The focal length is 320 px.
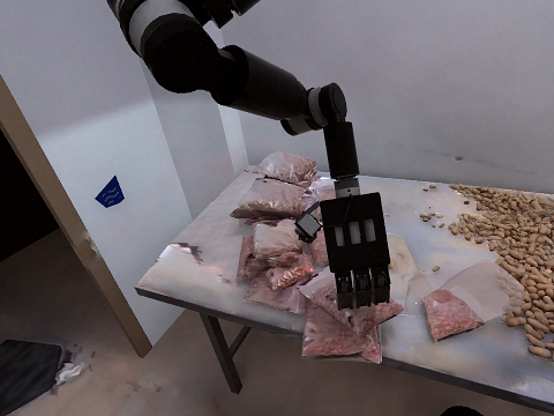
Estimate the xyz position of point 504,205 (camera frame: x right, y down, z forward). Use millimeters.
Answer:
(779, -9, 1021)

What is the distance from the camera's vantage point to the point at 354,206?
1.700 ft

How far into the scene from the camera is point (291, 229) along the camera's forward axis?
0.927m

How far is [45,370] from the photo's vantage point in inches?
67.57

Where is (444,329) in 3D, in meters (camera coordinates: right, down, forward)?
(0.375, 0.271, 0.678)

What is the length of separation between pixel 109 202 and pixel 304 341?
1109mm

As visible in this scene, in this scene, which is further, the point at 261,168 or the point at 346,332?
the point at 261,168

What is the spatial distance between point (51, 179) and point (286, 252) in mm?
949

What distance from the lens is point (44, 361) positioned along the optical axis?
69.58 inches

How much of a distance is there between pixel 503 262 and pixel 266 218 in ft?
2.338

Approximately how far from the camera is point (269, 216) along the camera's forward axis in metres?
1.075

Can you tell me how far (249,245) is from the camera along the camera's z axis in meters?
0.981

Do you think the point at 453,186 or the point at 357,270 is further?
the point at 453,186

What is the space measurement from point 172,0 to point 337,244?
0.391m

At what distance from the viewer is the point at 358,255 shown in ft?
1.697

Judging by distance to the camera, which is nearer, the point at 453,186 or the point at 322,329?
the point at 322,329

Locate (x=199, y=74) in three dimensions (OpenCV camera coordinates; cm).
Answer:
(-8.5, -14.8, 36.6)

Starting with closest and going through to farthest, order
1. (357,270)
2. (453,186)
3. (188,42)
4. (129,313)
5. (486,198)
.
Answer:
1. (188,42)
2. (357,270)
3. (486,198)
4. (453,186)
5. (129,313)

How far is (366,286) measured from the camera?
526 mm

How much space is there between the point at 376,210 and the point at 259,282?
0.478 metres

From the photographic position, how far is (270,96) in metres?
0.421

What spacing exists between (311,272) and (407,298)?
0.261m

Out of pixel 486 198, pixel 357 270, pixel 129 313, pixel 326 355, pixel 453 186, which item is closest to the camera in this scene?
pixel 357 270
